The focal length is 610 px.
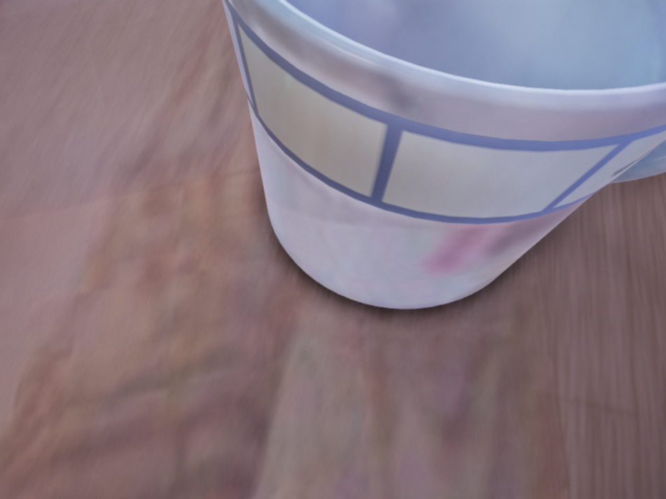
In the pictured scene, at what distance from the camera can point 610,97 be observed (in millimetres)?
67

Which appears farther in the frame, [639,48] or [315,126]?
[639,48]

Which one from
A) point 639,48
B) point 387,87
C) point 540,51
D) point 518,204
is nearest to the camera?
point 387,87

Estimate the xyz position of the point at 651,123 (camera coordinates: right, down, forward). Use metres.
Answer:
(0.037, -0.015, 0.074)

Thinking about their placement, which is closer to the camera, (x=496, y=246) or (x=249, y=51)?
(x=249, y=51)

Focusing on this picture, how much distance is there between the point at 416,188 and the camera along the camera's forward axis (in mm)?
87

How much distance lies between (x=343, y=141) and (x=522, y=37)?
0.074 m

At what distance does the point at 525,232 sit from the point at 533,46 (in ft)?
0.175

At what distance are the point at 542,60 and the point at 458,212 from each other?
0.063 meters

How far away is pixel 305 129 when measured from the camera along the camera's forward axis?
0.284ft

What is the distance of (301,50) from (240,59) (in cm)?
2.4

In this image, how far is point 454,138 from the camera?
7.4 centimetres

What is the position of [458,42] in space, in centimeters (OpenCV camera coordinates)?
(2.9, -4.8, 14.5)

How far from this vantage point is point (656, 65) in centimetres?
10.9

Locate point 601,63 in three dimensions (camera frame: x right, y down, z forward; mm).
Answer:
(52, -36, 123)

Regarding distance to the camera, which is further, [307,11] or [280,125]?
[307,11]

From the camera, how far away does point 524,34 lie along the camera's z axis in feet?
0.448

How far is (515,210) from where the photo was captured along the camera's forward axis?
0.092 m

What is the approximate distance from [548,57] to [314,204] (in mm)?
66

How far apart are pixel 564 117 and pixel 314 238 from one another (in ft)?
0.191

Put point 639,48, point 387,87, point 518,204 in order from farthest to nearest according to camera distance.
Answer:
point 639,48, point 518,204, point 387,87

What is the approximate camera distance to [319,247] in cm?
12.0

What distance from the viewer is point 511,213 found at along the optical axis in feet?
0.305
